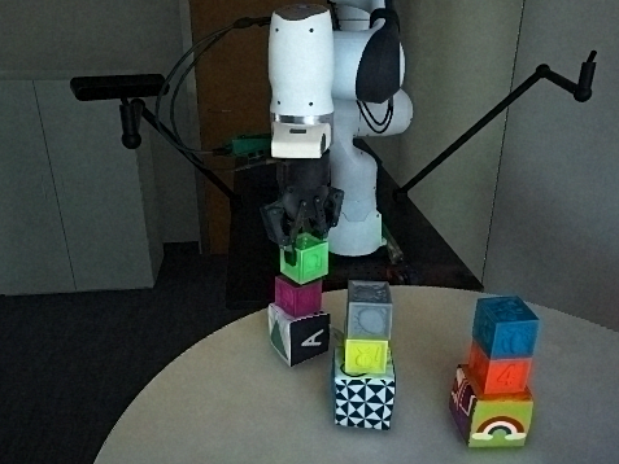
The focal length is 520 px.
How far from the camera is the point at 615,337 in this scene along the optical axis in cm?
89.7

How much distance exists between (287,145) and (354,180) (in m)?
0.576

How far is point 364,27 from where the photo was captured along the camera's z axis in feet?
3.588

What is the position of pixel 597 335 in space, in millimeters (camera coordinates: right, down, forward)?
(505, 181, 904)

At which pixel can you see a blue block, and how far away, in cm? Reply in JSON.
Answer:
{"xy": [504, 337], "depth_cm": 61.6}

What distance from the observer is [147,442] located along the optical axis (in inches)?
26.64

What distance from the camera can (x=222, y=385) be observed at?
78.1cm

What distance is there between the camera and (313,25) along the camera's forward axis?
0.644 meters

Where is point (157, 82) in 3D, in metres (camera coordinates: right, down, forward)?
(-0.284, -0.280, 0.987)

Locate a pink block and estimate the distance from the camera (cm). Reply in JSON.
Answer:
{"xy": [286, 287], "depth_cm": 80.7}

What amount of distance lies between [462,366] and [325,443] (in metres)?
0.210

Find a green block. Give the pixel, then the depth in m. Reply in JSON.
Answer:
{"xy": [318, 257], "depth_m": 0.794}

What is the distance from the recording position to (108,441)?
0.679 m

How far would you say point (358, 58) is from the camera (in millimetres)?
717

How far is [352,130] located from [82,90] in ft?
1.821

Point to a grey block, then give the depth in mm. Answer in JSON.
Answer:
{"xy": [364, 296], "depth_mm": 652}

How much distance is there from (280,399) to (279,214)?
0.269 metres

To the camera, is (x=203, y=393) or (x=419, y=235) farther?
(x=419, y=235)

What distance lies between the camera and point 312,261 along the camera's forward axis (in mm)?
783

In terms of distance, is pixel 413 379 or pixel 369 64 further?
pixel 413 379

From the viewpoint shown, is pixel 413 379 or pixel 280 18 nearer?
pixel 280 18

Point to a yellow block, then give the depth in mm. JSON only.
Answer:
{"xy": [361, 360], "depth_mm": 674}
